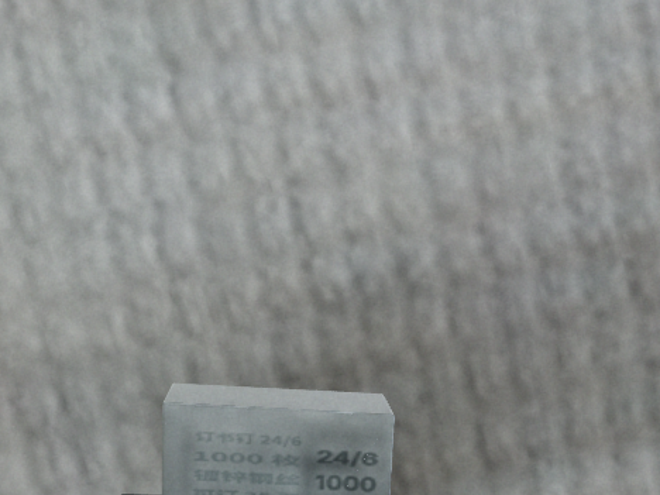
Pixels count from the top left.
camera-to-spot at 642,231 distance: 7 inches
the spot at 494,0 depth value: 7 inches
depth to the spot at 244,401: 6 inches
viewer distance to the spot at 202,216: 7 inches
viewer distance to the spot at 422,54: 7 inches
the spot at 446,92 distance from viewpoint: 7 inches
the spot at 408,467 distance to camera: 8 inches
